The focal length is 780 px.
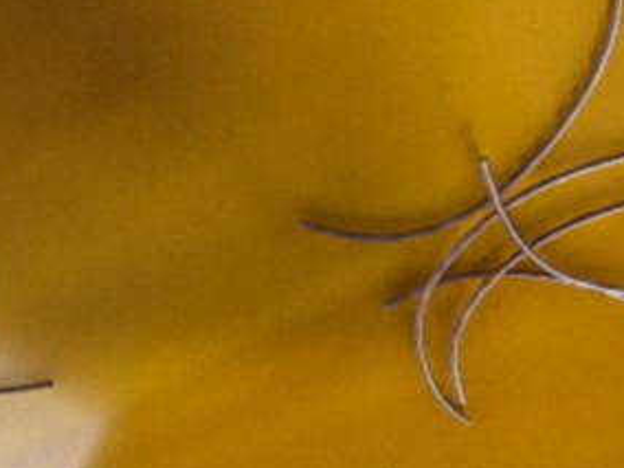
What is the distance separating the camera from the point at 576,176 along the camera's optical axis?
12.3 cm

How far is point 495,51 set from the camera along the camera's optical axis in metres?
0.112

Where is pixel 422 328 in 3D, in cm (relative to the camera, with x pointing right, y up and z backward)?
(2.1, -1.8, -14.5)

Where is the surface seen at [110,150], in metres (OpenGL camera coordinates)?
(-0.031, 0.014, -0.136)

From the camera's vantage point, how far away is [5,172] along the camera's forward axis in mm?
143

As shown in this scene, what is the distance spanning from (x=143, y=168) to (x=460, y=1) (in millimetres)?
60

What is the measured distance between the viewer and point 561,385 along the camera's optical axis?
154 millimetres

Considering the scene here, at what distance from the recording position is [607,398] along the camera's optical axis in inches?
6.10

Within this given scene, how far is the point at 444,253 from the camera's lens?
13.8cm

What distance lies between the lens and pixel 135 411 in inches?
7.07

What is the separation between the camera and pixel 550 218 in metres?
0.129

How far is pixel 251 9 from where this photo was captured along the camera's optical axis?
0.380ft

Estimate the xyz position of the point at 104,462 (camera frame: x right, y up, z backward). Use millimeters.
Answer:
(-46, -53, -193)
